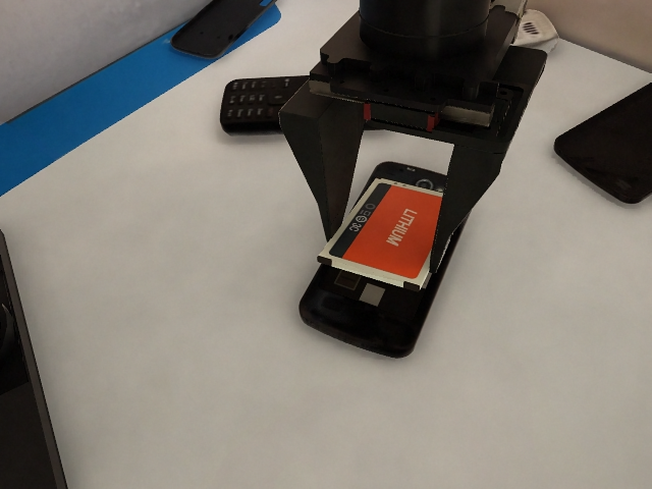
The depth of the black back cover at (198, 40) is 502 mm.
From the lens, the spot at pixel (313, 280) is about 331 mm away.
Between the spot at pixel (313, 176) and the spot at pixel (379, 174), the object deeper in the scene is the spot at pixel (379, 174).
Measured from the camera, the orange phone battery at (395, 237) is 311 mm away.
The distance from the camera to the spot at pixel (231, 22) is 515 mm.
The distance between the lens and the spot at pixel (4, 323) is 303 mm.
The distance from the camera to the spot at pixel (496, 131) is 235 mm.
